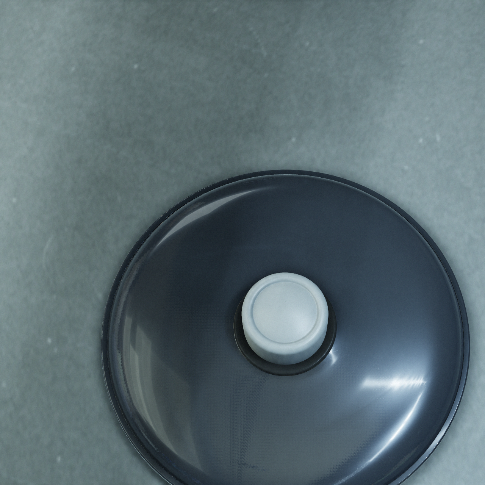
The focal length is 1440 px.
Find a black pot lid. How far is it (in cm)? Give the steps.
Location: (344, 380)
Edges: (102, 327), (468, 327)
Span in the image = 468 − 102 = 366 px
Real span ≈ 11.5 cm
Depth = focal length × real span / span in the image = 1440 × 11.5 / 366 = 45.2 cm
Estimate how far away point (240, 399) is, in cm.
43.7
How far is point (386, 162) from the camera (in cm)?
48.0
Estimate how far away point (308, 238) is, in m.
0.456
